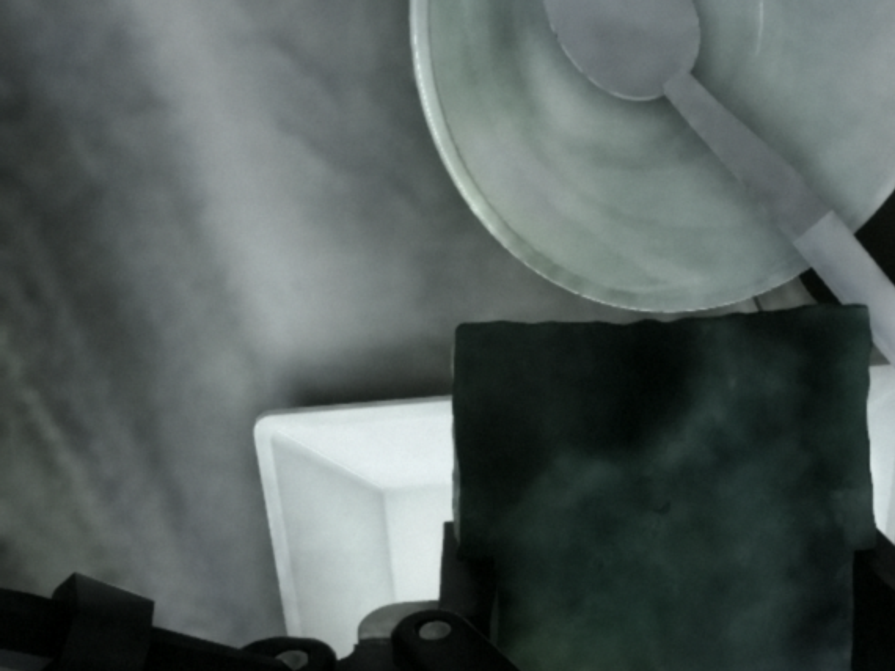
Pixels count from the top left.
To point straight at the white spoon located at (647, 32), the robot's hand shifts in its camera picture up.
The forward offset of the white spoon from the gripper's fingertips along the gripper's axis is 0.075 m.
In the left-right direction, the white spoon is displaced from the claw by 0.009 m to the right.
